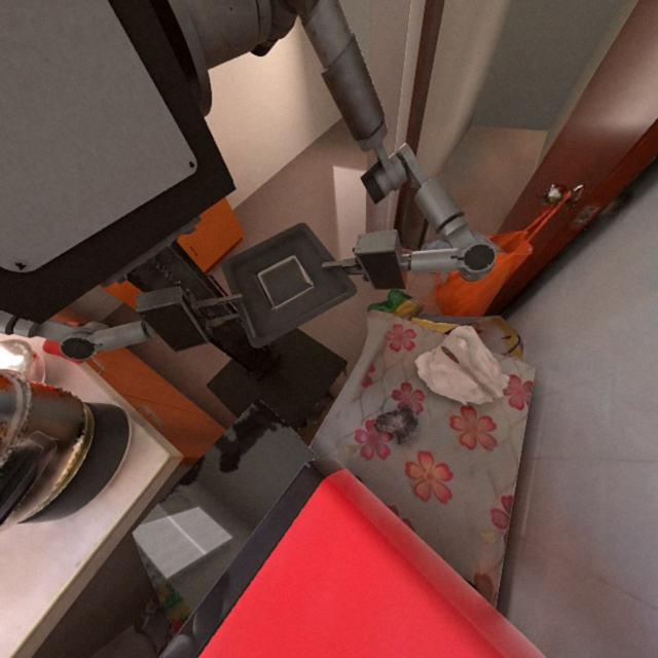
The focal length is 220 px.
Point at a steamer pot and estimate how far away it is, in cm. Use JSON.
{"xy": [60, 436], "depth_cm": 41.8}
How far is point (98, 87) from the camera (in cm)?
19.3
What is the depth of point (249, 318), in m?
0.508
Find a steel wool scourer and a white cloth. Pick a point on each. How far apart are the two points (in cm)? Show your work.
Steel wool scourer: pixel (401, 425), depth ≈ 48.7 cm
White cloth: pixel (441, 371), depth ≈ 51.8 cm
Offset across the image ≈ 15.3 cm
Depth offset = 51.8 - 48.7 = 3.1 cm
Straight-line distance = sqrt(offset across the image^2 + depth offset^2) = sqrt(15.3^2 + 3.1^2) = 15.6 cm
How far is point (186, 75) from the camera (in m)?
0.263
